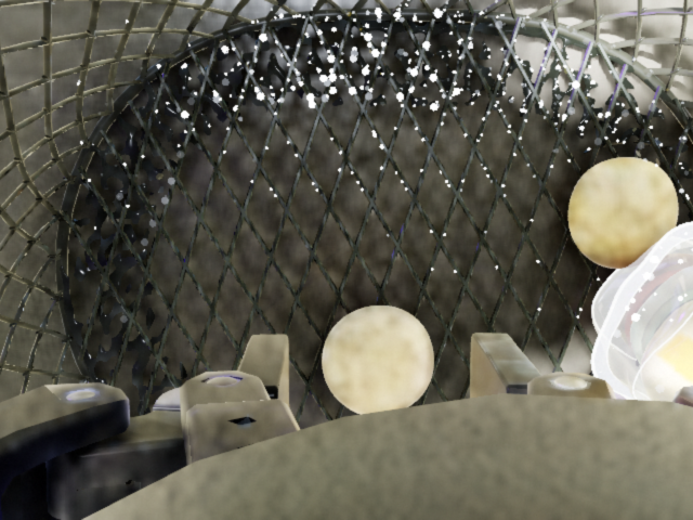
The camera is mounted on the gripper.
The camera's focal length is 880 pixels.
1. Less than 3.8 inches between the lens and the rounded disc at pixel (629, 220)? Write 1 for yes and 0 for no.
0
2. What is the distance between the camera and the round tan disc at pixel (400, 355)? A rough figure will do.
7 inches
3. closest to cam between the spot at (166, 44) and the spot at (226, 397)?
The spot at (226, 397)
